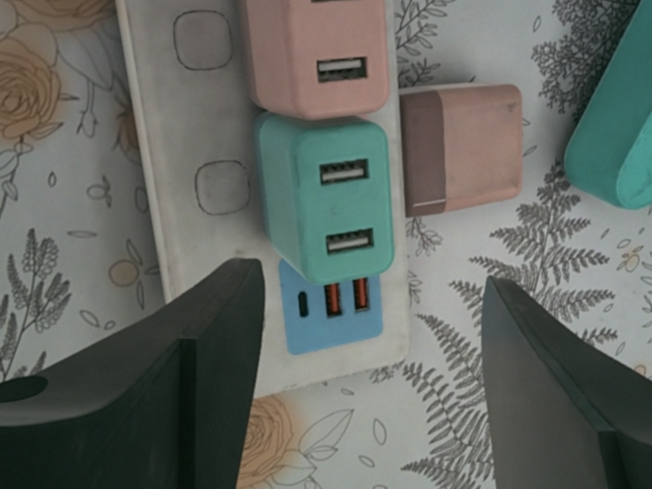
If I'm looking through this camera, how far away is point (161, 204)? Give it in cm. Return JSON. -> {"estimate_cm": 21.8}
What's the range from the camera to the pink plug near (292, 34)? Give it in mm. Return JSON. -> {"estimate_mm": 170}
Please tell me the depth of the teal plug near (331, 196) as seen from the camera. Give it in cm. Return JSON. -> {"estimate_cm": 18.3}
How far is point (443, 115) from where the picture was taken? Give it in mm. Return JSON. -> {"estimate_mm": 239}
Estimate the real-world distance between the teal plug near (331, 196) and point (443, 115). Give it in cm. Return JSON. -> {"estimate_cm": 7.3}
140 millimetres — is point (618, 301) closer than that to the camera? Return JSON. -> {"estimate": false}
